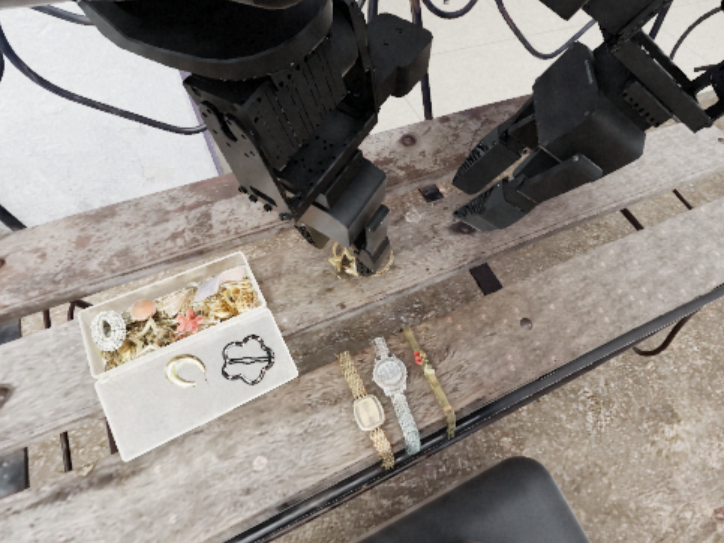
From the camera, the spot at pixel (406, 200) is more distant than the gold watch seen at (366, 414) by 29.5 inches.
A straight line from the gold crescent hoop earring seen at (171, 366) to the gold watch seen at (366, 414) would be 7.0 inches long.
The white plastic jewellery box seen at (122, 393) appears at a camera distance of 15.0 inches.
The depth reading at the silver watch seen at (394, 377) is 15.8 inches.
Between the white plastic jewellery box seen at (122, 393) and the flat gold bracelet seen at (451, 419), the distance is 11.5 inches.
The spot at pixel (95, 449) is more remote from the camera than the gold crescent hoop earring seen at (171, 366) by 16.8 inches.
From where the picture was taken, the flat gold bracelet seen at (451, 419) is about 15.3 inches away.
